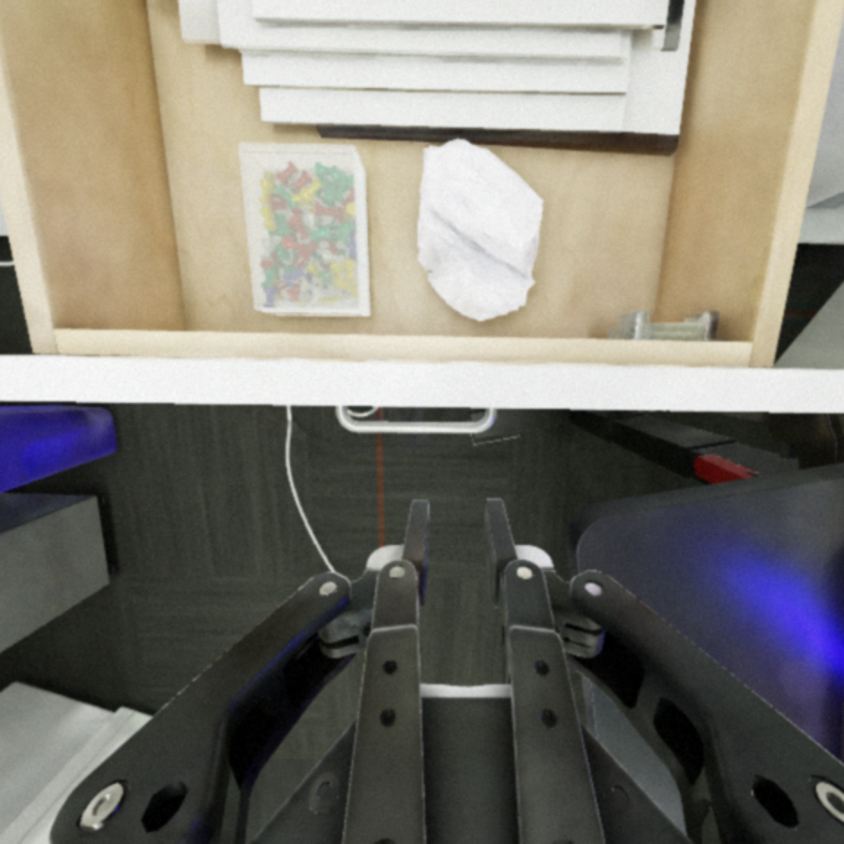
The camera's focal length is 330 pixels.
Input: Ignore everything else; how wide is the crumpled paper? [cm]
Output: 7.6 cm.
Input: Identify whichever of the blue bin seen at (28, 449) and the crumpled paper lies farther from the camera.
Output: The blue bin.
Input: dist the crumpled paper seen at (500, 230) to the blue bin seen at (28, 449)? [cm]
Output: 113.2 cm.
